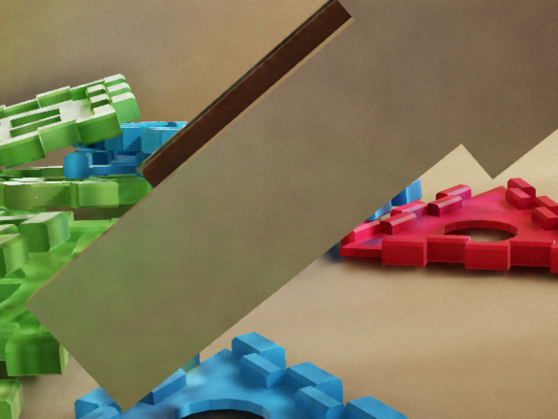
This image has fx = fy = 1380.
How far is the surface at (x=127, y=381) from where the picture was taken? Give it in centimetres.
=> Close to 15.0 centimeters.
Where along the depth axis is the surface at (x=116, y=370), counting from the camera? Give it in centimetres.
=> Around 15.0 centimeters.
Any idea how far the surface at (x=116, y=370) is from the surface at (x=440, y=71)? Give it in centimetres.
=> It's about 4.8 centimeters.
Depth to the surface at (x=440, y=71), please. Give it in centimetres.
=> 13.5 centimeters.
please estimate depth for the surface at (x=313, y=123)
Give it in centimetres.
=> Its depth is about 13.8 centimeters.
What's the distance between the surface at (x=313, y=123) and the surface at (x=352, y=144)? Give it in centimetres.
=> Around 0.4 centimeters.
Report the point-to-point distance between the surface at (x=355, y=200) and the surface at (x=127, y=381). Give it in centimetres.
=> About 3.3 centimeters.
